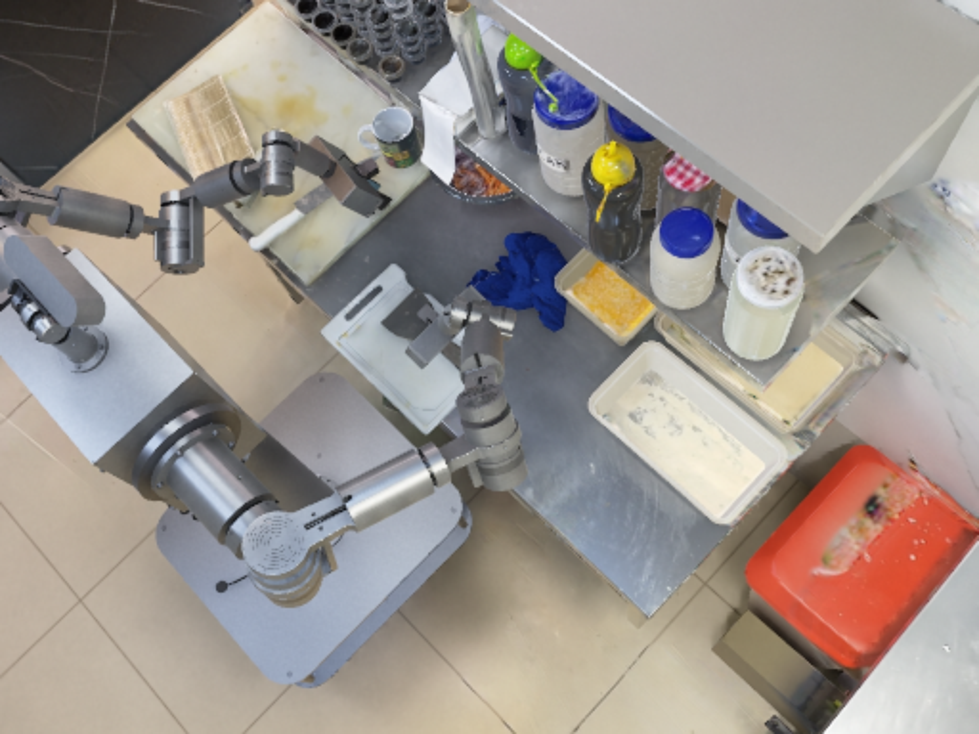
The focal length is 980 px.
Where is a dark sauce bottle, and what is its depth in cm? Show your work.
Position in the image: (620, 228)
Edges: (587, 208), (640, 208)
Apparent size = 640 - 587 = 53 px
Physical size ≈ 7.3 cm
Depth = focal length · physical size / apparent size = 980 · 7.3 / 53 = 135.0 cm
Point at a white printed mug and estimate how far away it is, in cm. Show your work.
Position in the image: (400, 130)
Edges: (380, 152), (412, 120)
Apparent size = √((412 - 380)² + (152 - 120)²) = 45 px
Physical size ≈ 9.4 cm
Depth = focal length · physical size / apparent size = 980 · 9.4 / 45 = 204.7 cm
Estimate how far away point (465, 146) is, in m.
1.590
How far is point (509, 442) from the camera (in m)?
1.294
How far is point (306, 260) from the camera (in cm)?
193.4
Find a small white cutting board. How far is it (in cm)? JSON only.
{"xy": [433, 406], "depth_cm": 180.3}
